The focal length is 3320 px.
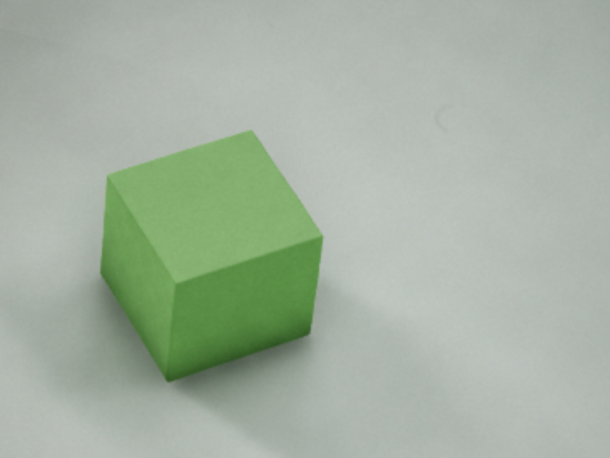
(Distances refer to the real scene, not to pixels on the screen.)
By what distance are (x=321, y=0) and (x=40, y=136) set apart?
8.2 cm

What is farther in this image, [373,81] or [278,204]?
[373,81]

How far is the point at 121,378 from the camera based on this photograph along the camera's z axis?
707mm

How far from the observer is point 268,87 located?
2.525 ft

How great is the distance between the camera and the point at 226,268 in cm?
68.8

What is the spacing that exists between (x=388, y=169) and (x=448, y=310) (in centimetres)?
4.3

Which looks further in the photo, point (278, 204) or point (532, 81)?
point (532, 81)

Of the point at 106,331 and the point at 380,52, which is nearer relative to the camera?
the point at 106,331

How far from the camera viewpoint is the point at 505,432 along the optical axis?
27.80 inches

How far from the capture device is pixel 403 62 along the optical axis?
77.9 centimetres

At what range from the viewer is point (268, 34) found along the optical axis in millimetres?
782

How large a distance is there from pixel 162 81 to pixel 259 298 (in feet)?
0.283

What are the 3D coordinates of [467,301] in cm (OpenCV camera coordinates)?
(3.6, 1.6, 73.0)

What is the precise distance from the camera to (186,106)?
763 millimetres

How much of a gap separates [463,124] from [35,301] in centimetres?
11.4

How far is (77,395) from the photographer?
27.66 inches

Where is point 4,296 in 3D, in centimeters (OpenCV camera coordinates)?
(-6.5, 1.5, 71.9)

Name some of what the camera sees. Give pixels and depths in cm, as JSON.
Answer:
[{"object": "green block", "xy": [193, 279], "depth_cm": 68.5}]
